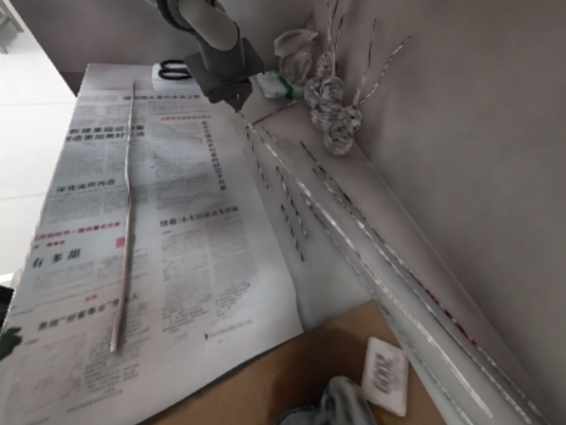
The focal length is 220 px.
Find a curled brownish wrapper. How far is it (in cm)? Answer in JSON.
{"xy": [300, 61], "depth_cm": 50.8}
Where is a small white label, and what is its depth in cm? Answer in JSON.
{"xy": [385, 370], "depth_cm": 23.0}
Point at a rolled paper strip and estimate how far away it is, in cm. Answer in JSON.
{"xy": [394, 300], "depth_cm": 23.2}
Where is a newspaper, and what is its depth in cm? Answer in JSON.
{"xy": [184, 324], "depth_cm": 23.9}
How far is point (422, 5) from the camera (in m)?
0.293
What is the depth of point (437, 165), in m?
0.323
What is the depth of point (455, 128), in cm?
28.9
